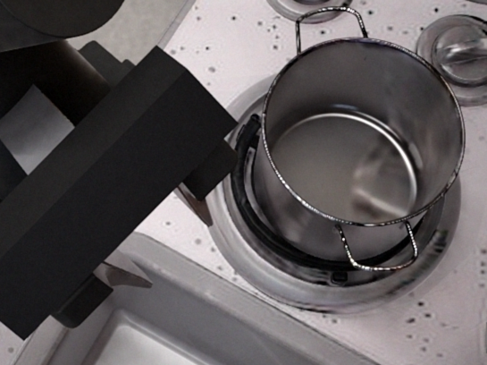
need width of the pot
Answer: Something like 9.3 cm.
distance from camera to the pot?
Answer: Close to 68.1 cm.
